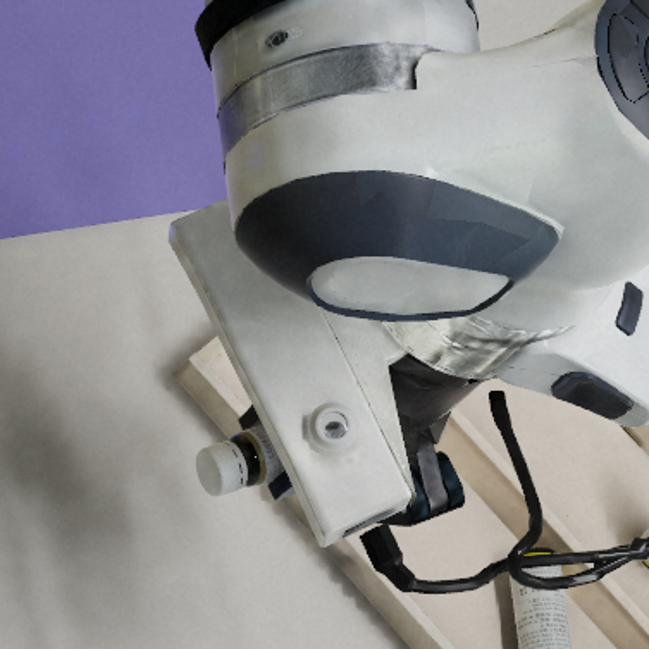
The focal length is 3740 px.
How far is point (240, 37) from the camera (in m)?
1.301
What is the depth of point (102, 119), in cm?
175.2
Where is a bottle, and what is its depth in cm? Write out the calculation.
Location: (548, 622)
Endpoints: (516, 633), (569, 626)
Apparent size = √((569 - 516)² + (633 - 626)²) = 53 px
Actual size ≈ 2.4 cm
Depth = focal length · actual size / apparent size = 3740 · 2.4 / 53 = 169.4 cm
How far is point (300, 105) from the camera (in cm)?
127.4
